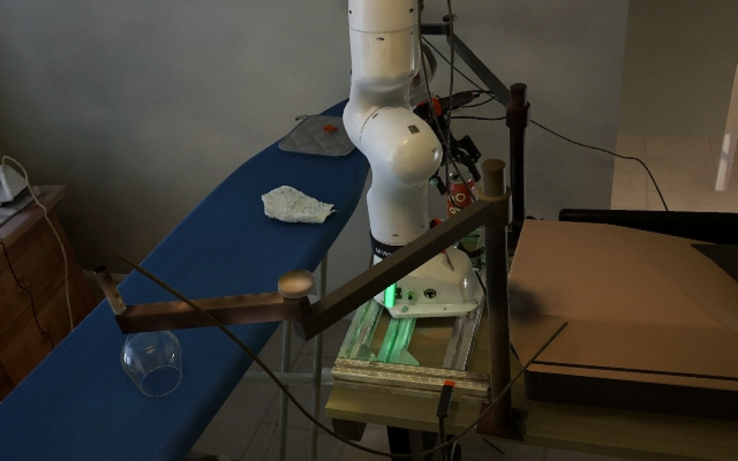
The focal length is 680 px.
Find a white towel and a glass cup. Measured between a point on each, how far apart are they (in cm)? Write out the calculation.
White towel: at (279, 199), depth ≈ 149.2 cm
Glass cup: at (153, 353), depth ≈ 106.8 cm
Gap in the image plane ≈ 29.6 cm
Depth gap = 149.2 - 106.8 = 42.4 cm
Total distance = sqrt(gap in the image plane^2 + depth gap^2) = sqrt(29.6^2 + 42.4^2) = 51.7 cm
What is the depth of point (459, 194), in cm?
144.8
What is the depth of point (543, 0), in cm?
172.5
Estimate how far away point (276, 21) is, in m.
1.983
